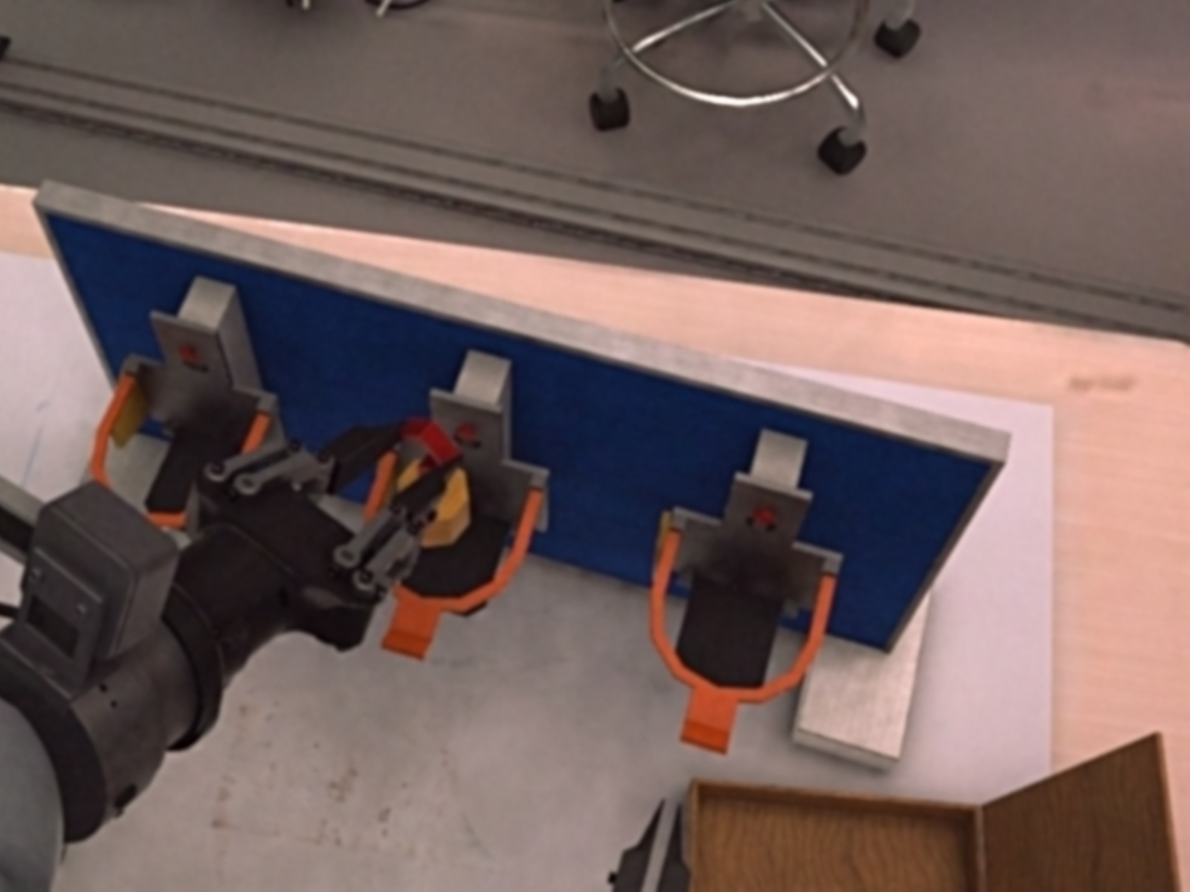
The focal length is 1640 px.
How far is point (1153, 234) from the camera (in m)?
1.899
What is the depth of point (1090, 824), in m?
0.816
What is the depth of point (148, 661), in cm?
56.0
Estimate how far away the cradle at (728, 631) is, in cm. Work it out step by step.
Actual size ~ 12.8 cm
Edge pixels: (700, 747), (766, 479)
Apparent size = sqrt((766 - 700)**2 + (747 - 479)**2) = 276 px
Depth = focal length * actual size / apparent size = 1640 * 12.8 / 276 = 76.1 cm
